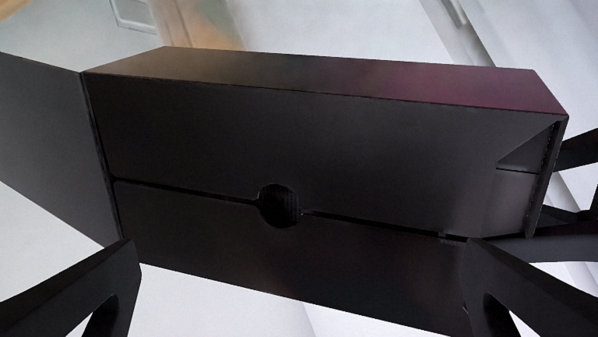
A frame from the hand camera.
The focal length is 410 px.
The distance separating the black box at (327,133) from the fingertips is 5 cm.
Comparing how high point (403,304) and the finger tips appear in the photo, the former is lower.
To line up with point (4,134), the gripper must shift left.
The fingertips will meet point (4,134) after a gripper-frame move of 18 cm left, 3 cm down and 14 cm forward.
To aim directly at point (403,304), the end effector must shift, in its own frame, down.
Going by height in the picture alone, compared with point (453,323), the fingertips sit higher.
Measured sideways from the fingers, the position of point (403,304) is 4 cm right.
